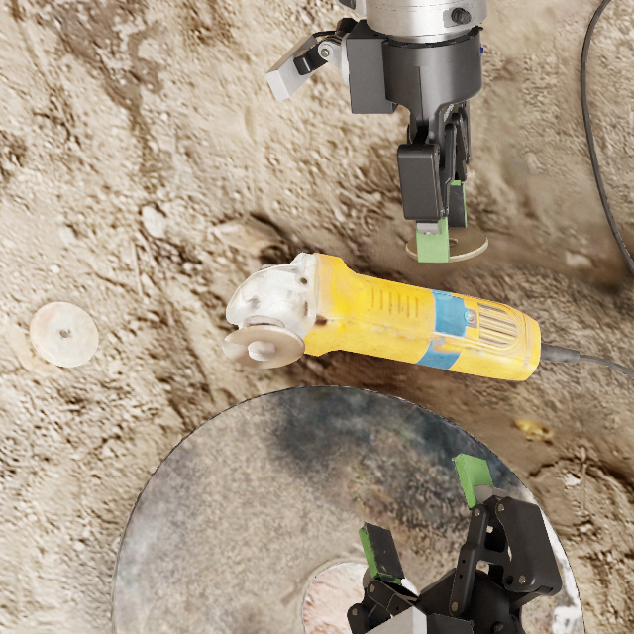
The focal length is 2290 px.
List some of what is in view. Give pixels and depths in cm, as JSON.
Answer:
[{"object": "yellow angle grinder", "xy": [273, 302], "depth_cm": 183.4}, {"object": "round beige disc", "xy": [87, 336], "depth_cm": 182.7}]

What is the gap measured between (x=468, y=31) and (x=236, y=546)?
41.4 cm

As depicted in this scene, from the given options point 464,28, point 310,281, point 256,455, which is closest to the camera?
point 464,28

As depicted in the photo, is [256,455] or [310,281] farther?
[310,281]

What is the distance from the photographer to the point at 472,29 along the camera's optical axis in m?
1.662

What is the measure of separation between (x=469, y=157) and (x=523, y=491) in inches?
10.47

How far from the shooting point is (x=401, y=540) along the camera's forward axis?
1.742 m

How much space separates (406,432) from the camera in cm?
178.1

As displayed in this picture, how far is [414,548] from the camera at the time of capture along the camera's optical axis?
1743mm

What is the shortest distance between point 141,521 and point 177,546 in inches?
1.28

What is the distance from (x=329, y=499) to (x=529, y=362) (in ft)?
0.856

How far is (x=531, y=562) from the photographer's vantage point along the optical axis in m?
1.321

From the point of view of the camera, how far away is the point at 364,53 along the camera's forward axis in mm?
1660

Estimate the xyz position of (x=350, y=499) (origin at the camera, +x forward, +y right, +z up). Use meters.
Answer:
(1.742, 0.025, -0.139)

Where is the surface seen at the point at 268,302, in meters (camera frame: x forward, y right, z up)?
(1.832, -0.038, 0.011)

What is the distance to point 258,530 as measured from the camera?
1706 millimetres

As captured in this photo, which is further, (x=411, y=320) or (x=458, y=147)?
(x=411, y=320)

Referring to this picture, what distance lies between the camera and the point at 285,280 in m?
1.837
